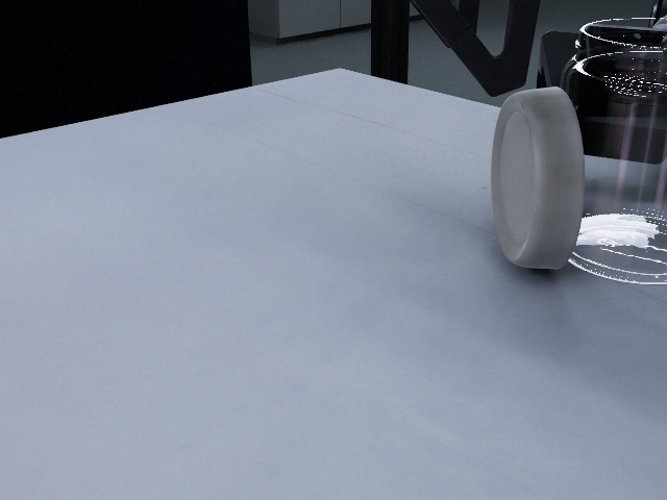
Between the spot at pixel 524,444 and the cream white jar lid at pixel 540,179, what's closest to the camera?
Looks like the spot at pixel 524,444.
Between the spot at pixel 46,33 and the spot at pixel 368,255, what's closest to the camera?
Looks like the spot at pixel 368,255.
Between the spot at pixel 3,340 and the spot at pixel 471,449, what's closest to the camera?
Looks like the spot at pixel 471,449.
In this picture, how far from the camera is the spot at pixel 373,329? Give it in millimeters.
Close to 342 millimeters.
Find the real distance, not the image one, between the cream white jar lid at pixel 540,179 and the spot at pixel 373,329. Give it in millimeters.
Approximately 93 millimeters.
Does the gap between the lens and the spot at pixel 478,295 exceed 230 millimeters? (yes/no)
yes
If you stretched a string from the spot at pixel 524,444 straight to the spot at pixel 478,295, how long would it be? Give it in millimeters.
Roughly 104 millimeters.
